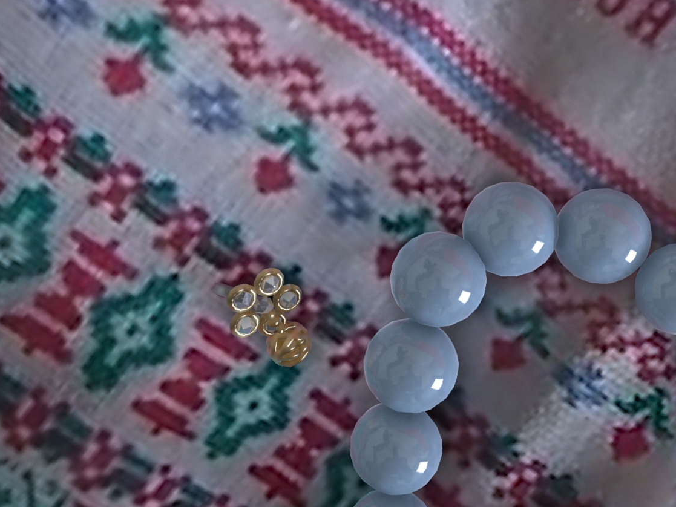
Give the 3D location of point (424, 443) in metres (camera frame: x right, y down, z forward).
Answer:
(0.010, 0.023, 0.106)

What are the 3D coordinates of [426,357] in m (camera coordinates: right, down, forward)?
(0.010, 0.012, 0.103)

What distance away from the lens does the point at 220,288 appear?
10.9 centimetres

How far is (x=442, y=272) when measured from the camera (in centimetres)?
10.1

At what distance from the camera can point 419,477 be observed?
10.7 cm

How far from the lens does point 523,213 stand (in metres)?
0.102

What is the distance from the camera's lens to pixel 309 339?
0.365 feet

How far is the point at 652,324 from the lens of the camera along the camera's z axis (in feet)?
0.345

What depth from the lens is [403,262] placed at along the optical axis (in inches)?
4.07

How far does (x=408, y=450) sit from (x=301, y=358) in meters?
0.017

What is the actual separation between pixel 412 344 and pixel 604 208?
2.7cm

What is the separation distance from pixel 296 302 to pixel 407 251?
1.6cm

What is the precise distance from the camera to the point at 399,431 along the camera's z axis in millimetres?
106
